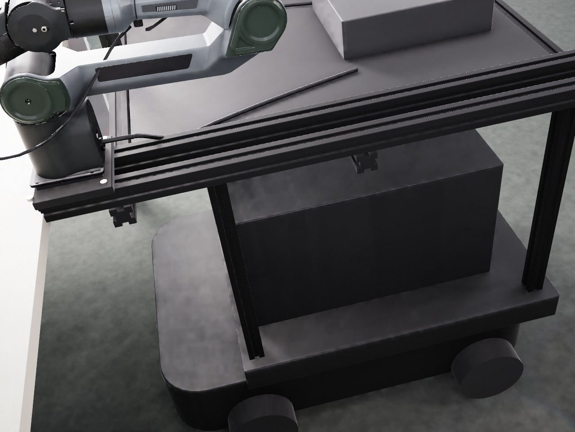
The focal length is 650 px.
The 3D distance between the thin dark strip located at (316,84) and the point at (355,328) comes to 0.51 m.
The direct distance between the point at (497,322) and the point at (317,197) works out to 0.46 m.
Of the point at (542,322) and the point at (485,146), the one in front from the camera's view is the point at (485,146).
The distance from the camera to the point at (355,328) comes out to 1.28 m.
The distance from the camera to the thin dark strip located at (316,84) is 1.02 m.
The scene depth at the point at (418,365) is 1.37 m.
Measured point to point, the point at (542,322) and the point at (418,365) are 0.38 m apart.
The point at (448,412) appears at a camera distance of 1.40 m.
